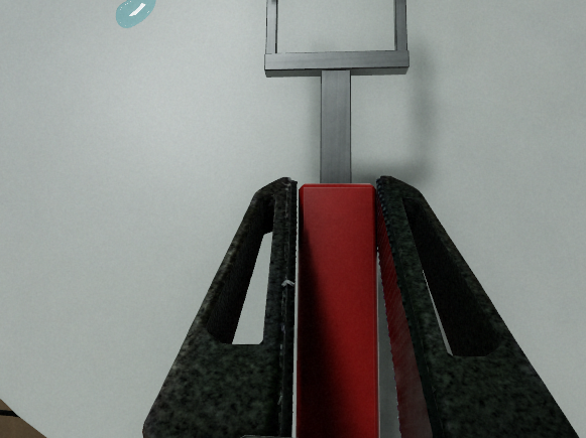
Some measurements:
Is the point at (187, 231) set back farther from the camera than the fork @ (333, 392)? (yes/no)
Yes
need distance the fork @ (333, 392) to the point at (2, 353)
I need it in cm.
13 cm
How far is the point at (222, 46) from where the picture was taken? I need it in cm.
18 cm
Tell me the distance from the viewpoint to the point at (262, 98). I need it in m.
0.18 m
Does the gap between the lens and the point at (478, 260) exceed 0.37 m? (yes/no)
No
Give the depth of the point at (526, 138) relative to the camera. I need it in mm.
171 mm
